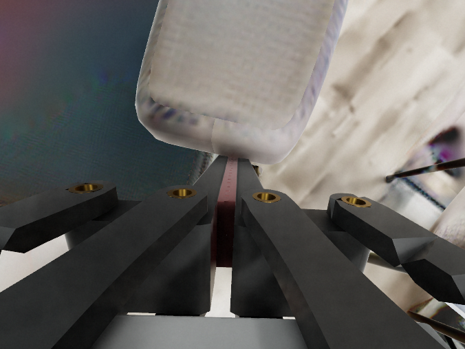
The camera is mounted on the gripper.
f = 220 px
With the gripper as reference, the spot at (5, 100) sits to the left.
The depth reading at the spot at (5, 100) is 12 inches.
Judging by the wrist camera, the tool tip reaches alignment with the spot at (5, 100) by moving up.
